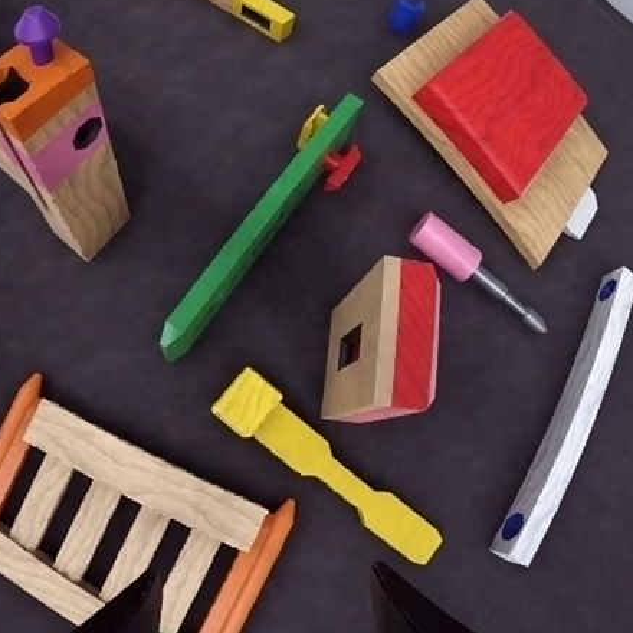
> What distance along the pointing axis separates the jaws from the spot at (534, 249)? (in millimetres) Number only.
146
> Relative to my gripper, is the bar at (544, 484) on the left or the right?
right
> To reach the spot at (171, 9), how far do I go left or right, up or down, forward or back? (in millimetres) Number only. Count right and down and forward as positive.
[-52, -224, 202]
> how far is the bar at (544, 484) in front of gripper along the direction its pointing
(in millimetres) Number only.
86
> Is the spot at (534, 249) right of the gripper or left of it?
right
